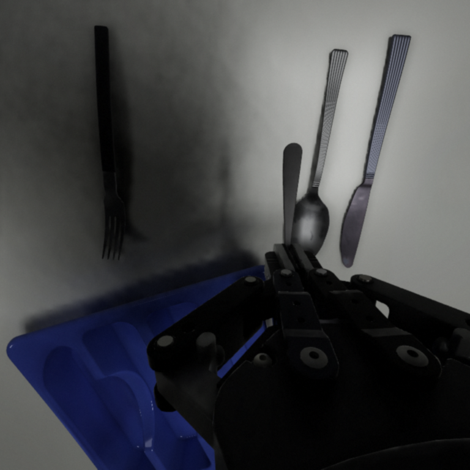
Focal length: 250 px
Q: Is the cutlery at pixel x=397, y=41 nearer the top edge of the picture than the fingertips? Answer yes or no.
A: Yes
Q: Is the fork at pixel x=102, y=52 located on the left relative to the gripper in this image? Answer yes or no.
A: Yes
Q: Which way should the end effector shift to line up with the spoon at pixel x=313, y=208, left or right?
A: right
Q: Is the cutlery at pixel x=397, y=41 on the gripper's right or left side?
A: right
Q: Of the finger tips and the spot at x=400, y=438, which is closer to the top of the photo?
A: The finger tips
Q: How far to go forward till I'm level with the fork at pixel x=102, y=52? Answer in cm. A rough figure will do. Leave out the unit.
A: 9
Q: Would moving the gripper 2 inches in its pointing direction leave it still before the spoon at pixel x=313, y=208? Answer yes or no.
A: Yes
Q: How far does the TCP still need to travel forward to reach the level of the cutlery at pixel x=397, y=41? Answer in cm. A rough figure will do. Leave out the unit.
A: 9
